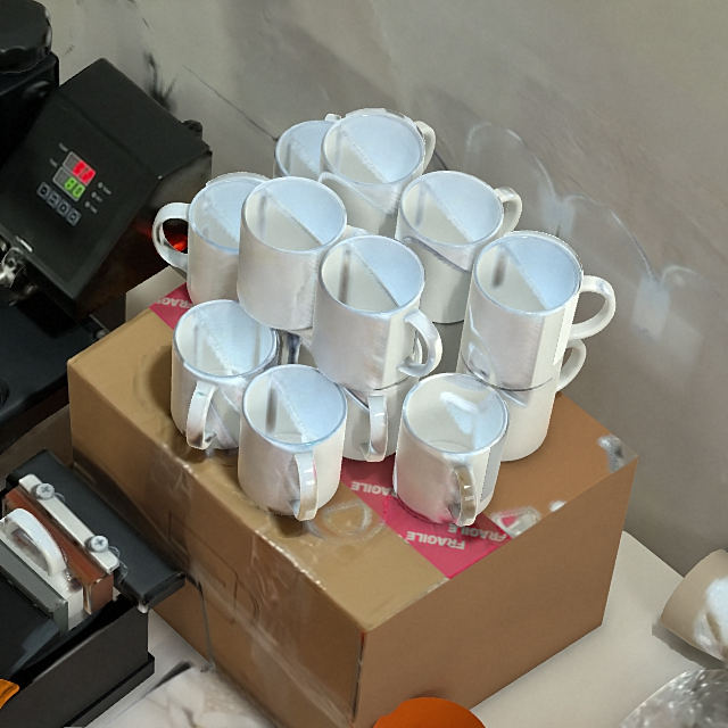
Q1. How far from the mug at (521, 273) is pixel (179, 191)? Give it in metres. Just the number.
A1. 0.35

Q2. Does the mug at (521, 273) fall at a range of less than 4 metres from the camera? Return a boolean.
A2. True

Q3. Taking depth into account, what's the distance between pixel (101, 248) and pixel (575, 600)? Give it in metres. Just the number.
A3. 0.51

Q4. What is the distance between pixel (559, 604) and pixel (278, 714), measured point to point? Give it in metres. Just the number.
A4. 0.26

